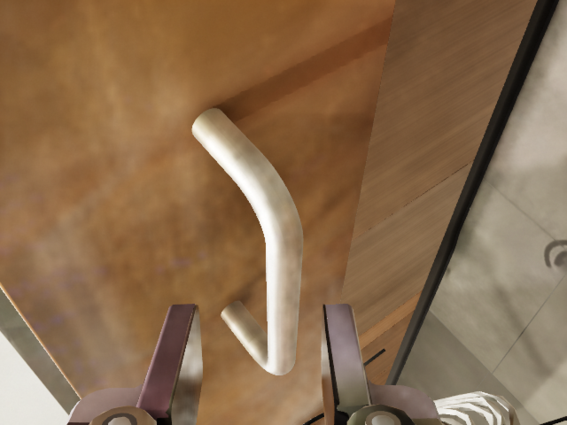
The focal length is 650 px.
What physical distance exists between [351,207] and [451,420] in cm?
30.7

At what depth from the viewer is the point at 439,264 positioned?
1653 millimetres

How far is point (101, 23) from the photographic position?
0.115m

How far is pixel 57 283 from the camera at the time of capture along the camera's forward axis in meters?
0.158

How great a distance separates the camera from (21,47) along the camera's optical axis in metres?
0.108

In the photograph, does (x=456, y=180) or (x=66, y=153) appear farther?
(x=456, y=180)

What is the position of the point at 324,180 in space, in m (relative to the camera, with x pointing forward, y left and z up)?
(0.209, -0.013, 0.010)

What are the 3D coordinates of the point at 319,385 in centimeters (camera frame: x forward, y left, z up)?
(38.5, -2.1, -10.3)

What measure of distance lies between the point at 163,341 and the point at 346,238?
0.132 m

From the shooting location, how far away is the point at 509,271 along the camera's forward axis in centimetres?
146.2

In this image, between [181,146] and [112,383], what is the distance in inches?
3.95

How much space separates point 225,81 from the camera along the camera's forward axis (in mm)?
146

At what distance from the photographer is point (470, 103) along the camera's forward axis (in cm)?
101.5

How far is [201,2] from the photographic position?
12.6cm

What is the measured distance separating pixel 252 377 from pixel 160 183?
165mm

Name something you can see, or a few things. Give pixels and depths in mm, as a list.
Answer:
- brown wooden panel [403,253]: 1322 mm

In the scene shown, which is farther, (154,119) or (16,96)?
(154,119)

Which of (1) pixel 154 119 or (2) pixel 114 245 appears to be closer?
(1) pixel 154 119
